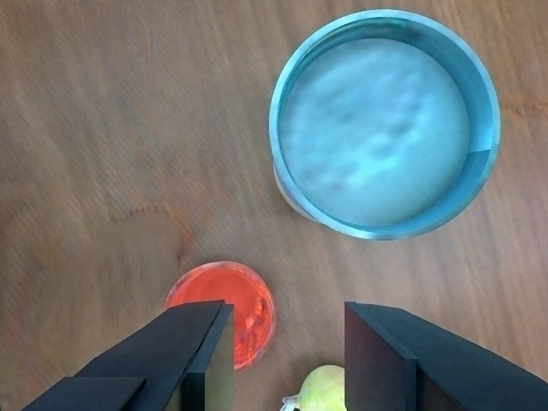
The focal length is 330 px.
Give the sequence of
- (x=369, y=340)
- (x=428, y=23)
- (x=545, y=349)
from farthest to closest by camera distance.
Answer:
1. (x=545, y=349)
2. (x=428, y=23)
3. (x=369, y=340)

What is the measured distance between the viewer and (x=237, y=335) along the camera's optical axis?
15.8cm

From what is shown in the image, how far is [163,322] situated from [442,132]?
92 mm

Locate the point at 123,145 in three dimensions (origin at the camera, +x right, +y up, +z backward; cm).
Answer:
(-7.7, 3.1, -16.9)

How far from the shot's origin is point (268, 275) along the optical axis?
0.551ft

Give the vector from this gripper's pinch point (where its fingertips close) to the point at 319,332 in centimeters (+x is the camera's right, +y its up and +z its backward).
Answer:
(2.0, -3.0, -8.8)

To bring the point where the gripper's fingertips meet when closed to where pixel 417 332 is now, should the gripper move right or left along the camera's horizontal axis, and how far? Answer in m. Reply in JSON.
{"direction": "right", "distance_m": 0.022}

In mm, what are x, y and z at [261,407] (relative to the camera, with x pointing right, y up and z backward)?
(-6, -103, -167)

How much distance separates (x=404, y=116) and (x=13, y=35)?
0.650 ft

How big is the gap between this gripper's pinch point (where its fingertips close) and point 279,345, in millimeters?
96

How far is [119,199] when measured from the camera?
0.169 metres

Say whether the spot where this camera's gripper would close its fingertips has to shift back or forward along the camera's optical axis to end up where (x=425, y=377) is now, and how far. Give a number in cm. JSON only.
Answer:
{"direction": "back", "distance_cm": 3.6}

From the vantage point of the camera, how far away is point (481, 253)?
0.168m

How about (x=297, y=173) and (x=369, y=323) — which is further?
(x=297, y=173)

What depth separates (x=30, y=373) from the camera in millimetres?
168

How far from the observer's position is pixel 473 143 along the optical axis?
3.79 inches

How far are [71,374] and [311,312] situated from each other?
127mm

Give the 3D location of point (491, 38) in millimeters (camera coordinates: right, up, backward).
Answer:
(114, 87, -169)

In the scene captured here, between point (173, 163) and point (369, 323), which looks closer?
point (369, 323)

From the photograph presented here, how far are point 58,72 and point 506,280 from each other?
0.836 feet

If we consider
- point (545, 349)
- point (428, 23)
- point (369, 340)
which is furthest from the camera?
point (545, 349)

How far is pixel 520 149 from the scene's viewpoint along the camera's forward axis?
0.168 m

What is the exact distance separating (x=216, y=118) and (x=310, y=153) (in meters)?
0.086

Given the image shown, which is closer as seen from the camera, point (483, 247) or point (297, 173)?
point (297, 173)

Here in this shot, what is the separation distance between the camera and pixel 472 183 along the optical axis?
0.091 metres

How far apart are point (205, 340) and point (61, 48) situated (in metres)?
0.182

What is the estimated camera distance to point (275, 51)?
169 mm
